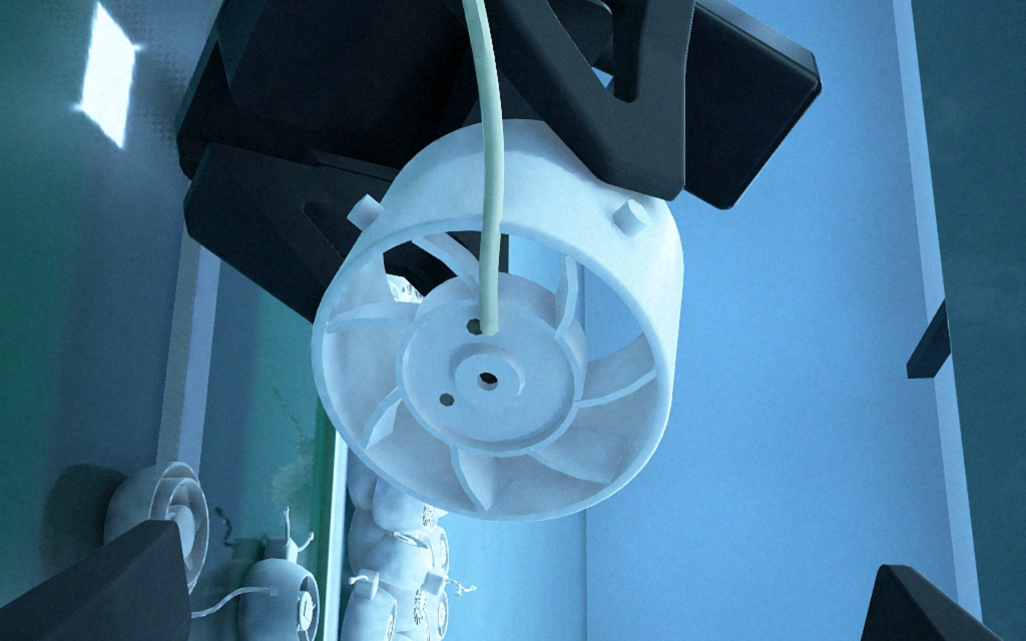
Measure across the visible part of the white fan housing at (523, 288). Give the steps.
True span ≈ 4.9 cm
Endpoints: (358, 201), (674, 368)
Span in pixels = √((674 - 358)² + (368 - 201)²) = 357 px
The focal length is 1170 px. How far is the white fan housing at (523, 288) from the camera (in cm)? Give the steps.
Depth = focal length · true span / span in pixels = 1170 · 4.9 / 357 = 16.1 cm
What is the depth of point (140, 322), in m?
0.565
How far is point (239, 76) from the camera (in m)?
0.218
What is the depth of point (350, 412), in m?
0.170
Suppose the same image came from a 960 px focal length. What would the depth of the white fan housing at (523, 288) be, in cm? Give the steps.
Depth = focal length · true span / span in pixels = 960 · 4.9 / 357 = 13.2 cm
